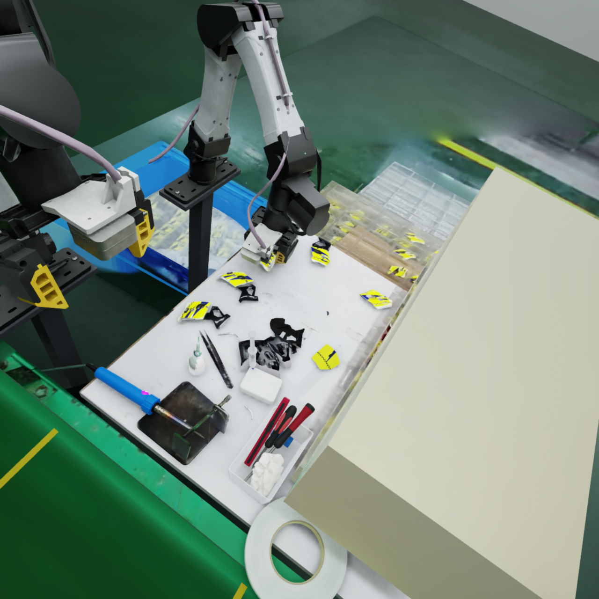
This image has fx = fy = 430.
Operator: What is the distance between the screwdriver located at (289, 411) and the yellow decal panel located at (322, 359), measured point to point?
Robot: roughly 17.1 cm
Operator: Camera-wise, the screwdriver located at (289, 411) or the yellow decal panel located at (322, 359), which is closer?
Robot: the screwdriver
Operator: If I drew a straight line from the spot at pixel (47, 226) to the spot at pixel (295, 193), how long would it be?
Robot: roughly 131.4 cm
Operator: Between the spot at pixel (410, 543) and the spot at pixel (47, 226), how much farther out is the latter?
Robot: roughly 122.4 cm
